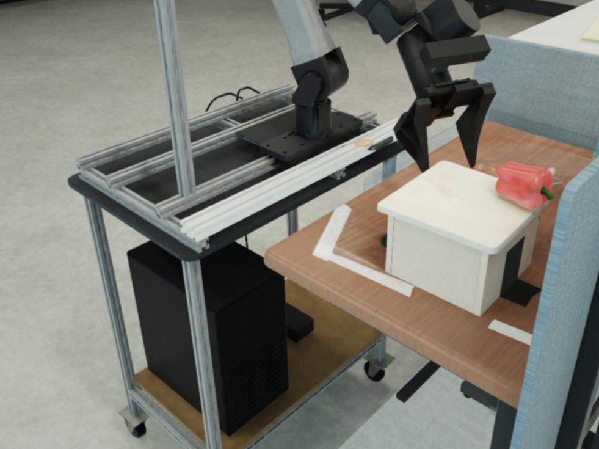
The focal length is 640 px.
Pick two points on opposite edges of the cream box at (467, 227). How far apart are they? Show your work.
Actual size ≈ 17.0 cm
Endpoints: (437, 296), (491, 175)
Size in pixels = √((491 - 437)² + (296 - 175)²) = 133 px
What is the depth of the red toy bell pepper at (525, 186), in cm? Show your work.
Actual size ≈ 6.3 cm
Endpoints: (497, 181), (551, 191)
Size in pixels = √((551 - 497)² + (191 - 181)²) = 55 px
Depth = focal length × actual size / size in pixels = 640 × 6.3 / 55 = 73.3 cm
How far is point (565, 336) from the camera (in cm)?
54.1
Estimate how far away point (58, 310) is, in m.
1.76
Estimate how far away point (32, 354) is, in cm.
161.2
